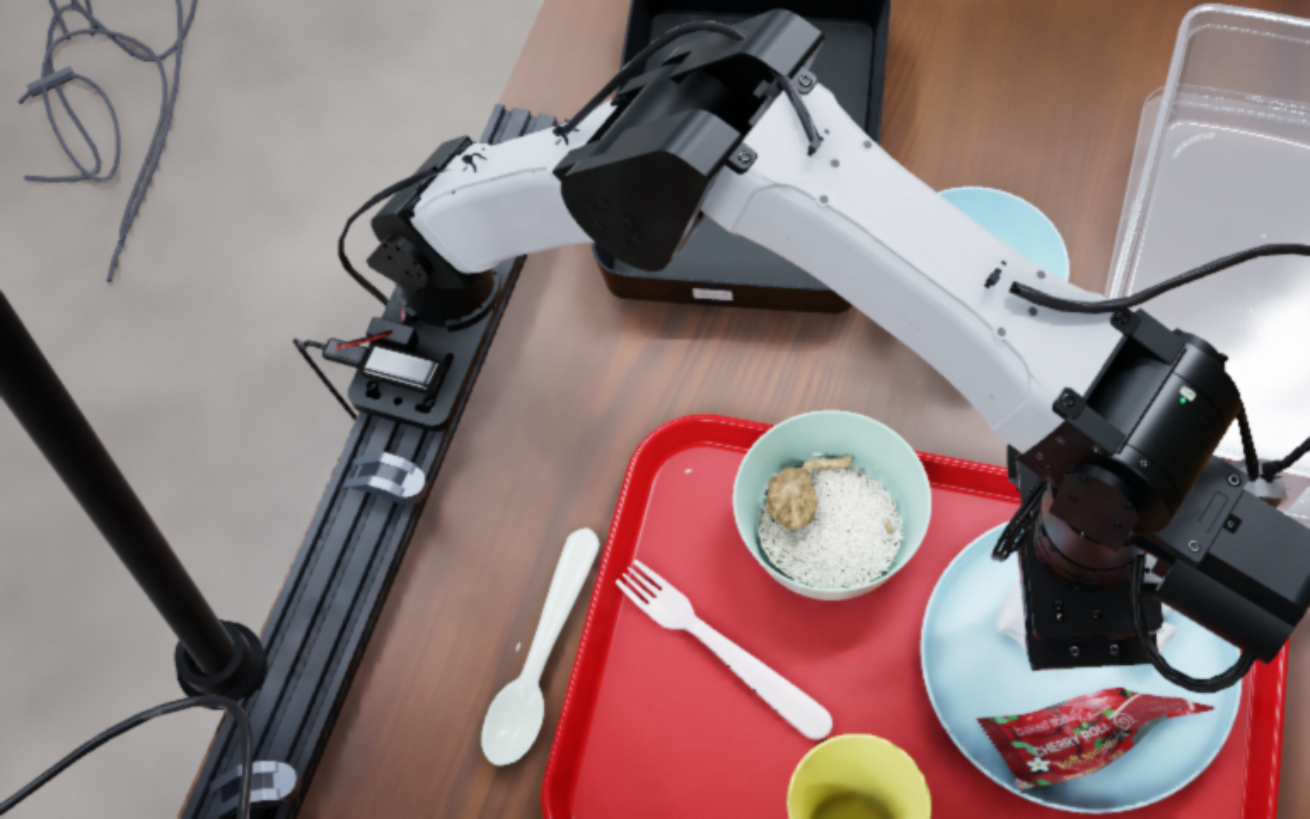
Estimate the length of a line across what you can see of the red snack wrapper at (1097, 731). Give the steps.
Physical span: about 13.1 cm
Opposite edges: (999, 754), (1212, 705)
Span in the image = sqrt((1212 - 999)^2 + (754 - 705)^2) = 219 px
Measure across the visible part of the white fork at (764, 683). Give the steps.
Physical span: about 13.5 cm
Opposite edges: (656, 597), (828, 735)
Span in the image = sqrt((828 - 656)^2 + (735 - 597)^2) = 221 px
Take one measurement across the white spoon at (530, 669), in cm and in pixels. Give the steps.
Physical span: about 15.5 cm
Opposite edges: (499, 764), (577, 530)
Span in the image = sqrt((577 - 499)^2 + (764 - 530)^2) = 247 px
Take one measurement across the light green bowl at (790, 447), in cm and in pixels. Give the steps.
Physical span: about 11.6 cm
Opposite edges: (771, 429), (893, 573)
Span in the image = sqrt((893 - 771)^2 + (573 - 429)^2) = 189 px
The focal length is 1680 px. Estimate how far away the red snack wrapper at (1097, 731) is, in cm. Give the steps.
Distance = focal length * physical span / span in the image = 1680 * 13.1 / 219 = 100.5 cm
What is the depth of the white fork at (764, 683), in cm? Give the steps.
Distance = focal length * physical span / span in the image = 1680 * 13.5 / 221 = 102.6 cm
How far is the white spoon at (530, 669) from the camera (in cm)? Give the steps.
Distance = focal length * physical span / span in the image = 1680 * 15.5 / 247 = 105.4 cm
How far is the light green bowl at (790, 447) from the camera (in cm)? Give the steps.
Distance = focal length * physical span / span in the image = 1680 * 11.6 / 189 = 103.1 cm
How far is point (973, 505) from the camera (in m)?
1.057
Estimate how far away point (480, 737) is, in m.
1.013
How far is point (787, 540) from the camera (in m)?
1.036
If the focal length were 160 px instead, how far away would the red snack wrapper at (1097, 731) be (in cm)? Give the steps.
Distance = focal length * physical span / span in the image = 160 * 13.1 / 219 = 9.6 cm
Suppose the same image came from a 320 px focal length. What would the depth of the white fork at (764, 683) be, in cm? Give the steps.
Distance = focal length * physical span / span in the image = 320 * 13.5 / 221 = 19.5 cm
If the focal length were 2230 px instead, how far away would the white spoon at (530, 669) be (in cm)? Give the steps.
Distance = focal length * physical span / span in the image = 2230 * 15.5 / 247 = 139.9 cm
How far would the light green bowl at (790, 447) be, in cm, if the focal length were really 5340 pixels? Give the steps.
Distance = focal length * physical span / span in the image = 5340 * 11.6 / 189 = 327.7 cm
